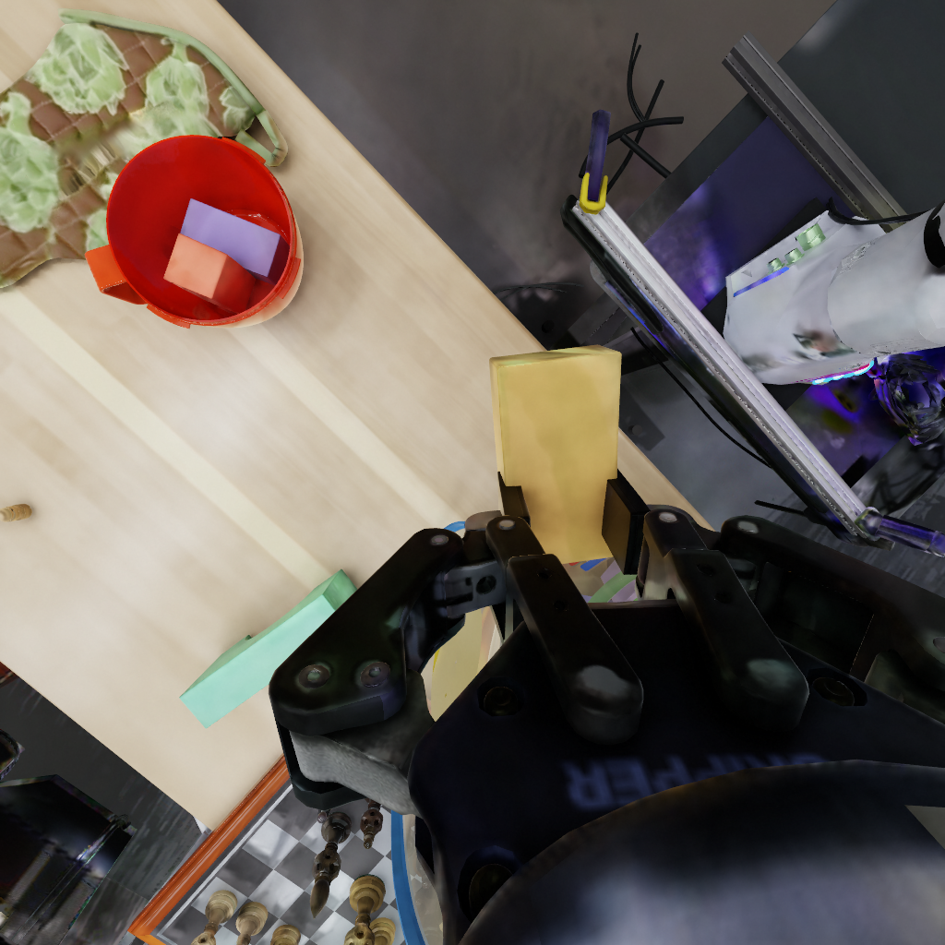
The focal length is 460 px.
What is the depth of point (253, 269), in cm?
39.5
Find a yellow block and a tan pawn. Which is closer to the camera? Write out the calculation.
Yellow block: at (548, 409), depth ≈ 14.3 cm
Tan pawn: at (257, 916), depth ≈ 46.5 cm
Compare the depths: 14.3 < 46.5
Closer to the camera: yellow block
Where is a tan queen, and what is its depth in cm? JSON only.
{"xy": [367, 885], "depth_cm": 47.1}
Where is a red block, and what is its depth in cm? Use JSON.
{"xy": [210, 265], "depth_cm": 35.5}
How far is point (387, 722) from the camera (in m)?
0.08
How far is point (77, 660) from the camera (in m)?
0.46
